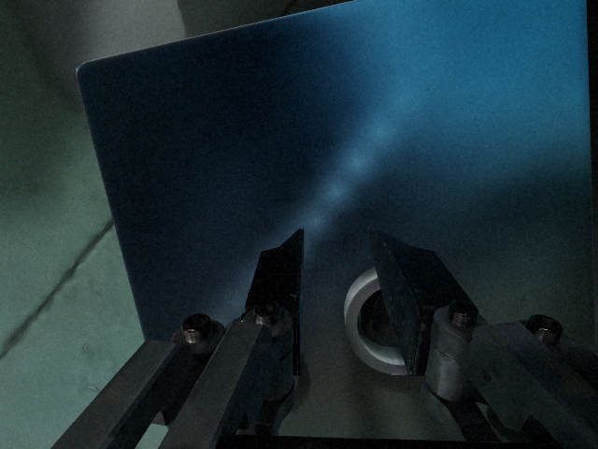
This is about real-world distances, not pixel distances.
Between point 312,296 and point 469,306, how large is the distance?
13.4 centimetres

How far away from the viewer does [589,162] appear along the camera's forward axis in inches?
6.68

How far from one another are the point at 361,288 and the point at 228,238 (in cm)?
8.1

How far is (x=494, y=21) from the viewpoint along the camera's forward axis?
0.16m

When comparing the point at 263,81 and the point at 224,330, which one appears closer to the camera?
the point at 224,330

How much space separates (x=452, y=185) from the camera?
175mm

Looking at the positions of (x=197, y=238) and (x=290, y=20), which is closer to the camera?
(x=290, y=20)

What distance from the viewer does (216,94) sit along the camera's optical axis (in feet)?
0.58

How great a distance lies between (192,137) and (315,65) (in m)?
0.08

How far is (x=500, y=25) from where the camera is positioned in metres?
0.16

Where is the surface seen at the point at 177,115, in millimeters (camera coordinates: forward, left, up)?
(182, 67, 60)

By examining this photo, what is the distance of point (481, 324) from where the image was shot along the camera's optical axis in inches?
2.50

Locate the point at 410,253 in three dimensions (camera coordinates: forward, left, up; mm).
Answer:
(94, -32, -8)

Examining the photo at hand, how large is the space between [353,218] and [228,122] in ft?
0.28

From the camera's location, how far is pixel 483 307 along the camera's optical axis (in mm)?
185

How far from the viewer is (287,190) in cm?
18.3

